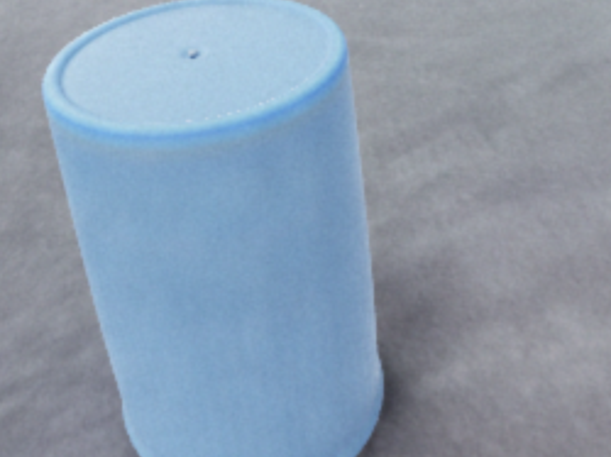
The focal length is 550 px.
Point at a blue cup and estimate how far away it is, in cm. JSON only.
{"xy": [211, 182], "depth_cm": 8.6}
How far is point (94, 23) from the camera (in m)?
0.41
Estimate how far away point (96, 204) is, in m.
0.10
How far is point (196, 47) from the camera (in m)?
0.10
